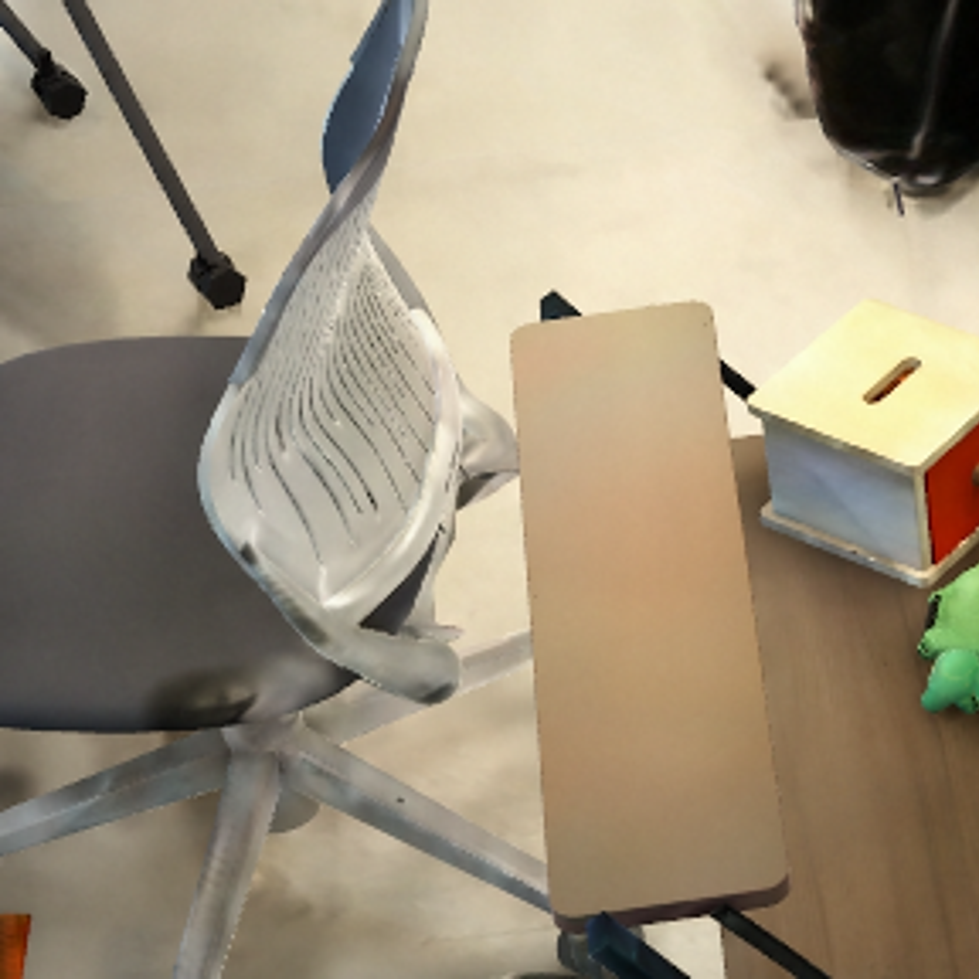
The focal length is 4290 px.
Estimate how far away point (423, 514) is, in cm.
348.7
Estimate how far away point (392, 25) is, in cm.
347.2
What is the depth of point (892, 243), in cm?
461.2
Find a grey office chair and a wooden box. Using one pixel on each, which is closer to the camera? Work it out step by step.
Grey office chair: pixel (290, 518), depth ≈ 336.8 cm
Wooden box: pixel (936, 484), depth ≈ 298.5 cm
Compare the depths: 298.5 < 336.8
Closer to the camera: wooden box
